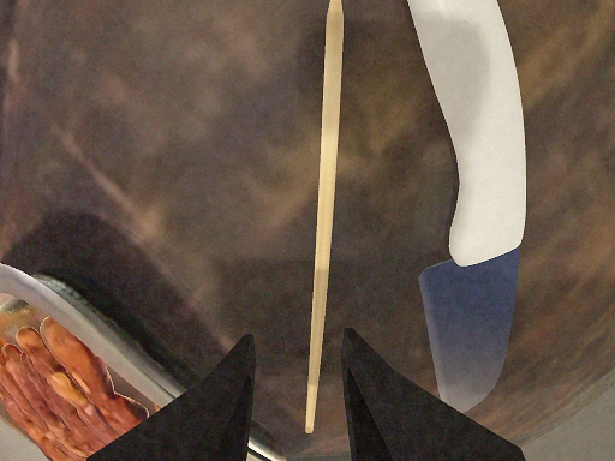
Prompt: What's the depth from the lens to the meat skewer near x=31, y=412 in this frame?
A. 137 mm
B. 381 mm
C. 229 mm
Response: A. 137 mm

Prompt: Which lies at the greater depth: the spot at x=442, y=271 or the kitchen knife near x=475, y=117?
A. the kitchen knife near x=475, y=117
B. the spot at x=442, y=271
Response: B. the spot at x=442, y=271

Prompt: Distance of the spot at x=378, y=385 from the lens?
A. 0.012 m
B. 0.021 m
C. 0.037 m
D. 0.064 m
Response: D. 0.064 m

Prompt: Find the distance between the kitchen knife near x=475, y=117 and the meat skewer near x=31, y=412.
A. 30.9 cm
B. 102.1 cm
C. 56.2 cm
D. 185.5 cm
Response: A. 30.9 cm

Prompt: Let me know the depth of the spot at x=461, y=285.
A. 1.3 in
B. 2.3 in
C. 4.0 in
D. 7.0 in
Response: C. 4.0 in

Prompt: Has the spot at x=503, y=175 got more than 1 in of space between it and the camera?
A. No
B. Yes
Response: B. Yes

